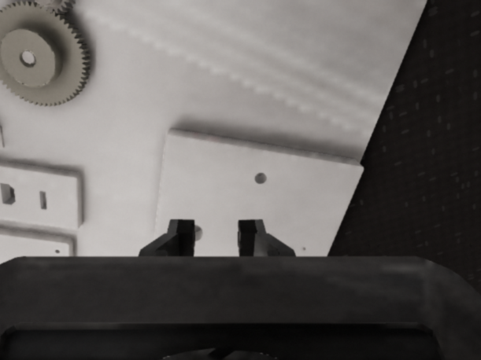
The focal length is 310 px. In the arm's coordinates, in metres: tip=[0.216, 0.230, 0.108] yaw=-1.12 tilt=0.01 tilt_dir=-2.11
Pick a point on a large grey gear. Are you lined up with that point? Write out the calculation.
Large grey gear: pixel (25, 22)
Where the gripper would land: (215, 189)
Gap right in the picture ≈ -0.118 m
Gap up in the picture ≈ 0.115 m
Picture right, in the arm's axes = (cos(yaw), sin(yaw)) = (cos(-1.12), sin(-1.12)) = (0.436, -0.900)
Picture up, in the arm's axes = (-sin(yaw), cos(yaw)) = (0.900, 0.436)
Move = gap right * picture right + gap up * picture up = -0.118 * (0.436, -0.900) + 0.115 * (0.900, 0.436) = (0.052, 0.156) m
Goal = tip + move = (0.216, 0.230) + (0.052, 0.156) = (0.268, 0.386) m
Length of the move = sqrt(0.052^2 + 0.156^2) = 0.164 m
Lined up (within 0.02 m)? 0.164 >= 0.02, so no
